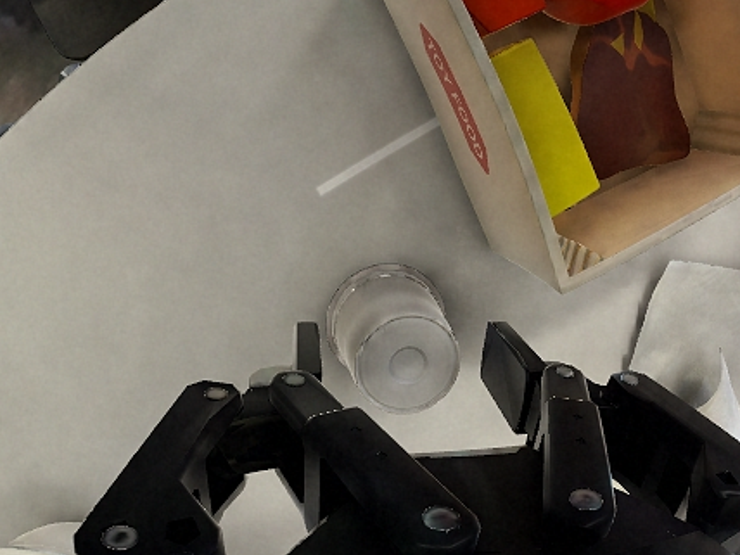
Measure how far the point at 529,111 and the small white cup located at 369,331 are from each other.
Around 3.7 inches

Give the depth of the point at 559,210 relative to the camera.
Around 6.8 inches

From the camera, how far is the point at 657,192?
Around 6.9 inches

